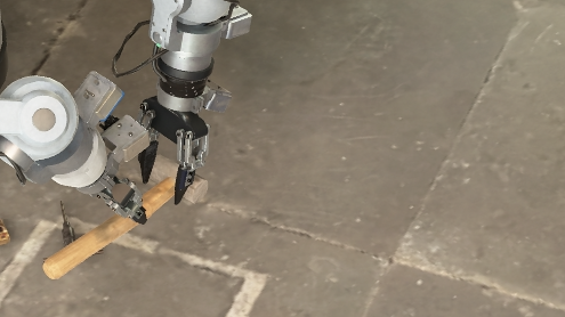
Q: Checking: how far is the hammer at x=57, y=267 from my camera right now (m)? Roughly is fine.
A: 2.6m from the camera.
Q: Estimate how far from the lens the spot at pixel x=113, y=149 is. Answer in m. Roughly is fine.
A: 2.6m from the camera.
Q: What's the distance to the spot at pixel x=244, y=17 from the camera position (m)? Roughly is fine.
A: 2.7m, roughly.
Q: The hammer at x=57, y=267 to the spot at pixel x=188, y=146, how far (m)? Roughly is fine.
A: Somewhere around 0.2m.
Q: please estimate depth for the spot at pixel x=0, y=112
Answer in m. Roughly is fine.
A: Roughly 2.4m.
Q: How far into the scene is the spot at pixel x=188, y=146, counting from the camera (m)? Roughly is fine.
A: 2.7m.
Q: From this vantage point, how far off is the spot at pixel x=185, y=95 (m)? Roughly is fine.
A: About 2.6m.
